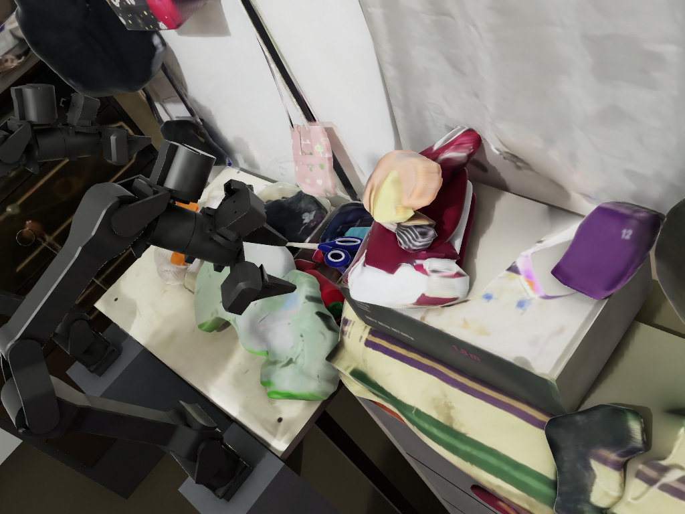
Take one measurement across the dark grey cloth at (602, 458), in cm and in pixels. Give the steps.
True size: about 8.9 cm
Edge pixels: (555, 464), (636, 454)
Size in pixels = sqrt((636 - 555)^2 + (464 - 454)^2) = 82 px
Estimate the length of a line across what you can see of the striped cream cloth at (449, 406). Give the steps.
True size: about 11.0 cm
Edge pixels: (429, 445), (468, 373)
Size in pixels = sqrt((468 - 429)^2 + (445 - 373)^2) = 82 px
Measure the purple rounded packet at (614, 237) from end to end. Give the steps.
True size: about 12.1 cm
Edge pixels: (581, 293), (634, 206)
Size in pixels = sqrt((634 - 581)^2 + (293 - 206)^2) = 102 px
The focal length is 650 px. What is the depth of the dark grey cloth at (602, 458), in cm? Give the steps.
Distance = focal length * true size / size in pixels = 650 * 8.9 / 82 = 70.5 cm
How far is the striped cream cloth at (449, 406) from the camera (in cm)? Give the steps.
Distance = focal length * true size / size in pixels = 650 * 11.0 / 82 = 87.2 cm
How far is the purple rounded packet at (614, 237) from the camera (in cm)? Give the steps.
Distance = focal length * true size / size in pixels = 650 * 12.1 / 102 = 77.1 cm
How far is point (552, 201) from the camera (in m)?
0.890
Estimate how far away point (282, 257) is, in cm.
117.5
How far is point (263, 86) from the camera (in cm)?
122.7
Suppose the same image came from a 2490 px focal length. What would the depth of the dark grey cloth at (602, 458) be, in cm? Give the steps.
Distance = focal length * true size / size in pixels = 2490 * 8.9 / 82 = 270.3 cm
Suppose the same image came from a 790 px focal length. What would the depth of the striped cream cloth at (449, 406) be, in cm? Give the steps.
Distance = focal length * true size / size in pixels = 790 * 11.0 / 82 = 106.0 cm
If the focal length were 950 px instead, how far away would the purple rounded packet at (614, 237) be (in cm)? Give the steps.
Distance = focal length * true size / size in pixels = 950 * 12.1 / 102 = 112.7 cm
